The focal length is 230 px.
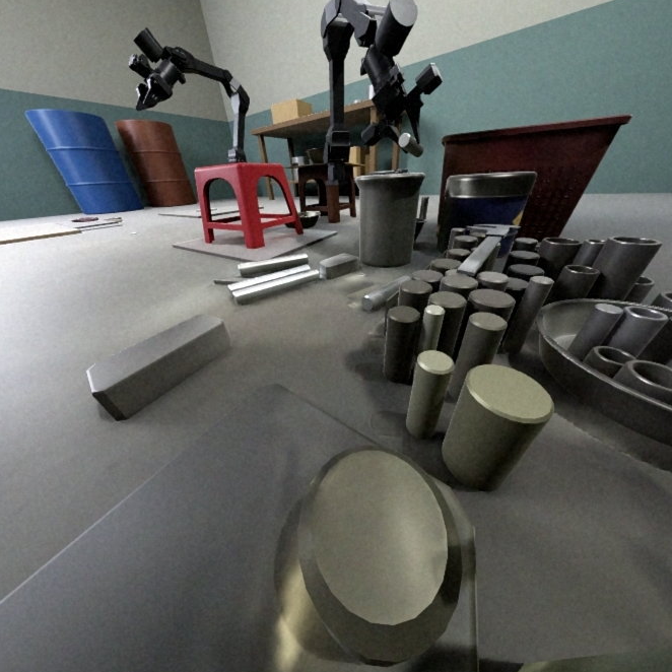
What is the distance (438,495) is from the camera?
0.332 ft

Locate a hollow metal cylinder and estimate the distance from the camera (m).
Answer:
[615,282], 0.289 m

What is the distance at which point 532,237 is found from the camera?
0.70 m

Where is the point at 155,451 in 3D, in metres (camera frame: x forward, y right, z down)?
(0.223, -0.167, 0.105)

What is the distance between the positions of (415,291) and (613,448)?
0.704 ft

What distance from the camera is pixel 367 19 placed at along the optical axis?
1.324ft

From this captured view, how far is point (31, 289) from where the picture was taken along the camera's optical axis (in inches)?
23.58

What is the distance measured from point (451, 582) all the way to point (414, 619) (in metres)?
0.02

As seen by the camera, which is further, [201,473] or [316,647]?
[201,473]

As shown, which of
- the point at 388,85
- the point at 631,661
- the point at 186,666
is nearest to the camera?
the point at 631,661

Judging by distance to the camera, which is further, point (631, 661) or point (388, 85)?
point (388, 85)

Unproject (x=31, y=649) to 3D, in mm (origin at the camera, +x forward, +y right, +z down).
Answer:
(109, -129, 132)

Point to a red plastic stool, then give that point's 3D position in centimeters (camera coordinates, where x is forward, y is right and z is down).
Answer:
[251,227], at (75.3, -28.7, -37.6)

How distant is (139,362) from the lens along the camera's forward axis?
0.26m

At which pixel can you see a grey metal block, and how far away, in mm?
(200,345), 300 mm

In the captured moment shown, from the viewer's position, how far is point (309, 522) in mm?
96

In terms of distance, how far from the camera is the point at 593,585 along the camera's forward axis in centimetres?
14.0

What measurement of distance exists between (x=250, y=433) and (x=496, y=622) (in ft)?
0.59

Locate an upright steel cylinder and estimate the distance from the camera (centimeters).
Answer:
(515, 406), 13.5 centimeters

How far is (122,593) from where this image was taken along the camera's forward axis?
12.0 cm

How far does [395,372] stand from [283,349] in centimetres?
16.3
